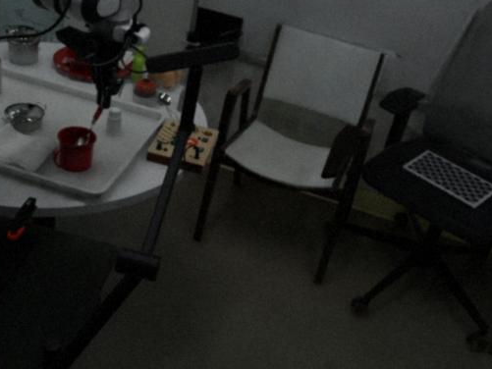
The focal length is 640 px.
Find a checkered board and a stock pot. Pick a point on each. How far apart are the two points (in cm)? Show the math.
Checkered board: pixel (445, 176), depth: about 228.0 cm
Stock pot: pixel (23, 56), depth: about 196.0 cm
Difference across the image: about 145.4 cm
Depth difference = 228.0 - 196.0 = 32.0 cm
Total distance = sqrt(difference across the image^2 + depth difference^2) = sqrt(145.4^2 + 32.0^2) = 148.9 cm
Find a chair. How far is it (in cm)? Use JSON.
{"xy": [318, 76], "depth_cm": 260.4}
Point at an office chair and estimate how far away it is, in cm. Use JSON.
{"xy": [487, 108], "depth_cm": 236.6}
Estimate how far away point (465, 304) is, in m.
2.32
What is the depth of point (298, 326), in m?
2.24
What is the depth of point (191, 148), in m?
1.67
